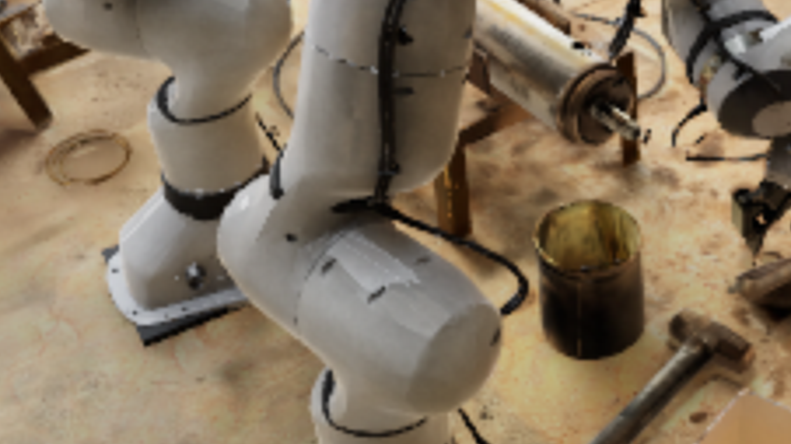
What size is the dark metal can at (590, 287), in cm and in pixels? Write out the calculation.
Real size ≈ 17.1 cm
Endpoints: (587, 199), (594, 359)
Apparent size = sqrt((594 - 587)^2 + (359 - 199)^2) = 160 px
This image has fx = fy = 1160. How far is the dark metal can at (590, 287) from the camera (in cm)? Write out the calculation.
Depth = focal length * real size / apparent size = 1160 * 17.1 / 160 = 124.0 cm
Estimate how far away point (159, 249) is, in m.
1.268
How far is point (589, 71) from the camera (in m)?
1.197
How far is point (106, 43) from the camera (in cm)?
112.8
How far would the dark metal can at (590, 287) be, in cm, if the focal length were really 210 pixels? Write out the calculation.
Depth = focal length * real size / apparent size = 210 * 17.1 / 160 = 22.4 cm
